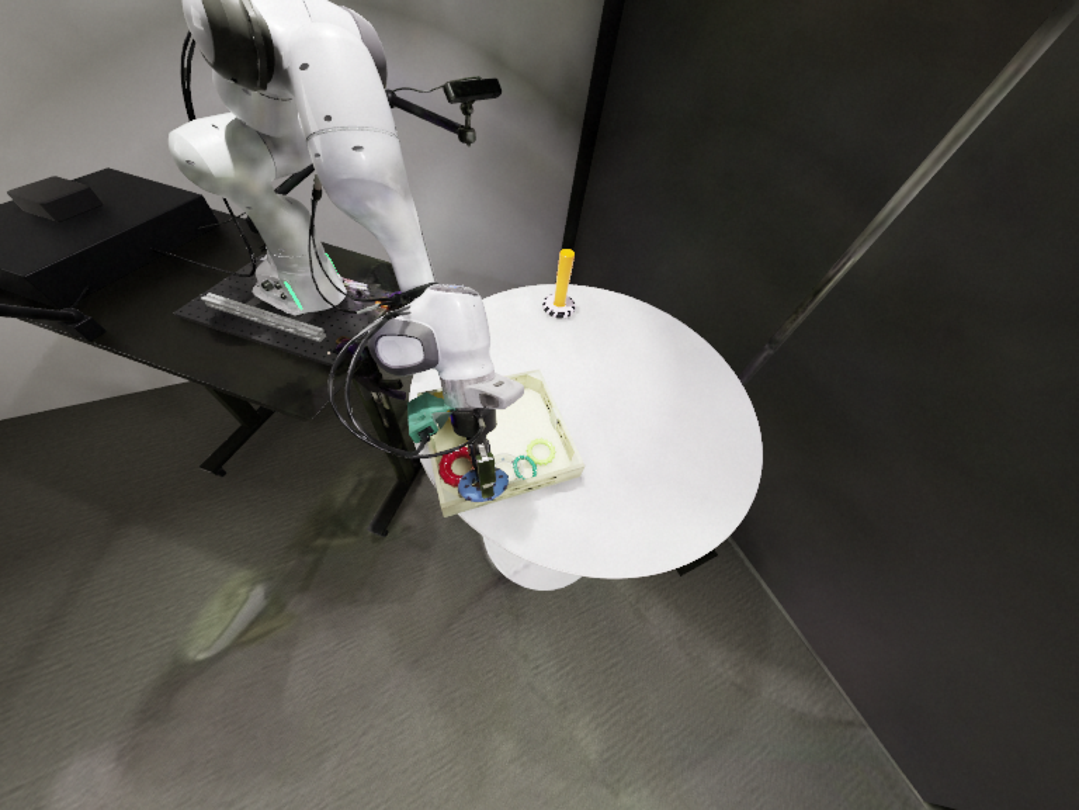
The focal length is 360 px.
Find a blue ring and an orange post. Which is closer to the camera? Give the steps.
Blue ring: at (500, 483), depth ≈ 66.7 cm
Orange post: at (557, 307), depth ≈ 108.8 cm
Depths: 66.7 < 108.8
Closer to the camera: blue ring
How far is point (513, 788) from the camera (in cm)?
122.9
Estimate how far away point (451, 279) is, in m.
2.240
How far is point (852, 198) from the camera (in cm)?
103.8
